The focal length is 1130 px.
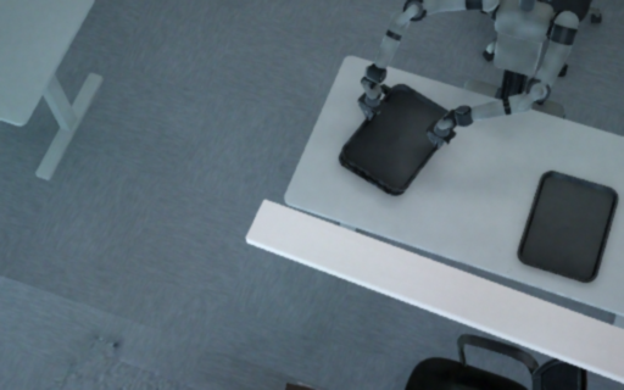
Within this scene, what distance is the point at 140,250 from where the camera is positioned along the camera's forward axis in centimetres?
520.5

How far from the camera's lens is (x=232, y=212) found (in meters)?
5.261

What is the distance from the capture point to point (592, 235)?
432.0 cm

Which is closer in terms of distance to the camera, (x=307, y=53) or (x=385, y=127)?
(x=385, y=127)

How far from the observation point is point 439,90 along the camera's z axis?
4635 millimetres

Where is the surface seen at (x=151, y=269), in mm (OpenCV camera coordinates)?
(-729, 341, 5161)

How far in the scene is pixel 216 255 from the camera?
517.3 cm

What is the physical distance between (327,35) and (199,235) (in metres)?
1.223

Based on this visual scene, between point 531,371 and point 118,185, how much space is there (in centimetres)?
217.9

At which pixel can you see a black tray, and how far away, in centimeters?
[569, 210], 437.1 centimeters

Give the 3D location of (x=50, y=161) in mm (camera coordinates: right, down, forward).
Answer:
(-1244, -159, 5396)

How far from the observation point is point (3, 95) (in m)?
4.747

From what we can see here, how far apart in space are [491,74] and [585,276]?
1.535 meters

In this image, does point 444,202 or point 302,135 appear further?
point 302,135

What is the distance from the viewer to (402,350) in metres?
4.930

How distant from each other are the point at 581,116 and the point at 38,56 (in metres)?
2.512

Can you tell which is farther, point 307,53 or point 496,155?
point 307,53

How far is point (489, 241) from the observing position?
4.338 meters
